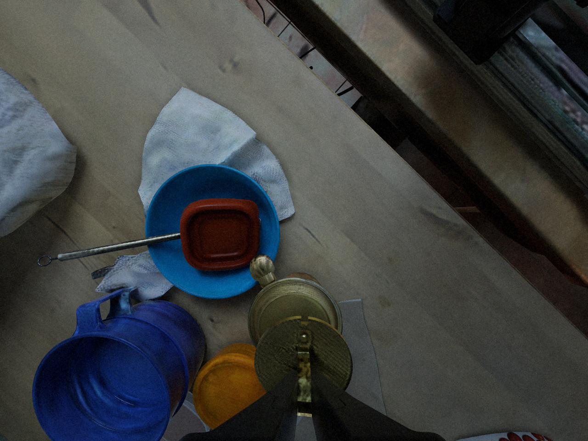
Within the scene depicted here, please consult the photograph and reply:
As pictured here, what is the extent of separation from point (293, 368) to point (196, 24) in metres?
0.305

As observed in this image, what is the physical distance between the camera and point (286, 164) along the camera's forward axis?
239 millimetres

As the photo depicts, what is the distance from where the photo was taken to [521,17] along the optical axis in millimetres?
185

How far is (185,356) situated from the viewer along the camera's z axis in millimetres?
210

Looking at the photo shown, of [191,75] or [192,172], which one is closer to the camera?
[192,172]

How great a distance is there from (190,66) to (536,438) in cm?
51.2

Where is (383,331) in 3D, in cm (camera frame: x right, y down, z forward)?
(9.3, 11.6, 25.0)

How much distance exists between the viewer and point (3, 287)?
0.262m

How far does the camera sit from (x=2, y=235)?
0.209 meters

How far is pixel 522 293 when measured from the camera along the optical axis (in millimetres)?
240

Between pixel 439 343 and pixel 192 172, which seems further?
pixel 439 343

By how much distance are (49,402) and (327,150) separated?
31.6 cm

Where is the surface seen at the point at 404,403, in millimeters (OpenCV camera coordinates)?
(117, 194, 255)

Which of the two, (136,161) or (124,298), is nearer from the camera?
(124,298)

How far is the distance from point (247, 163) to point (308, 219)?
0.081m

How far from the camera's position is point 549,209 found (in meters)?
0.281

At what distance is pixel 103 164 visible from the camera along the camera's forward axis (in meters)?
0.246
